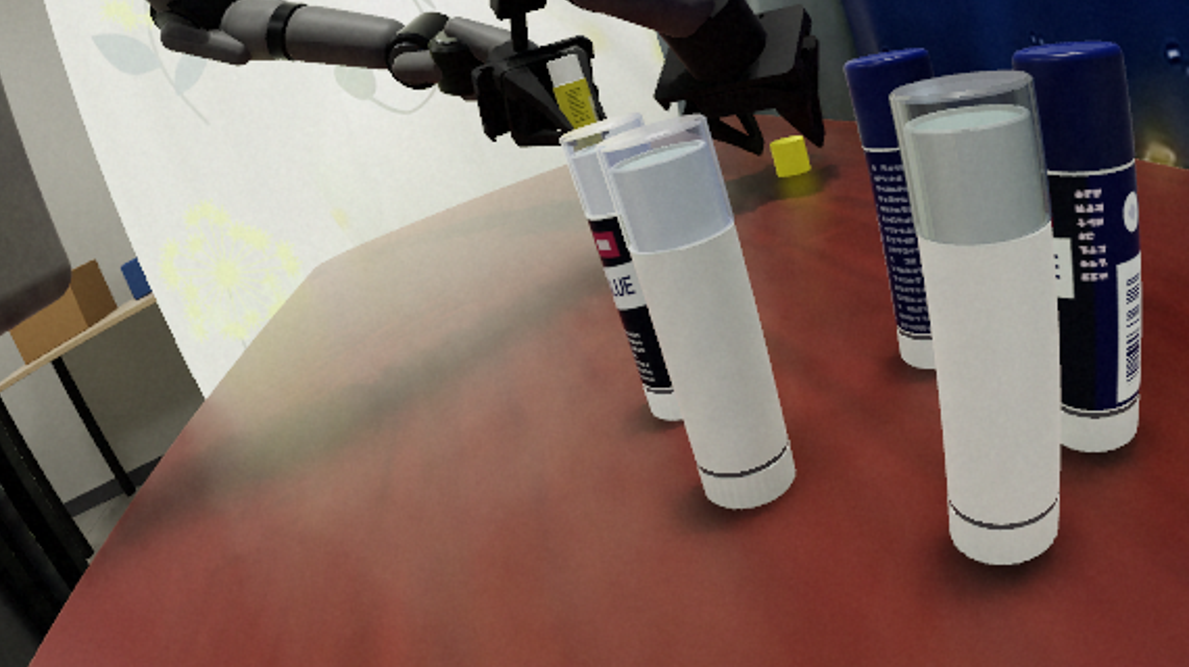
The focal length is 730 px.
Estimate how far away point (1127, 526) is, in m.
0.131
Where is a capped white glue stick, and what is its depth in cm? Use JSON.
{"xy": [977, 324], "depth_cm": 11.4}
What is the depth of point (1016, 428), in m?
0.120
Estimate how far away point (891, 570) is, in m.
0.148
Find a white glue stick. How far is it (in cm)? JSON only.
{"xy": [708, 288], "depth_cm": 15.6}
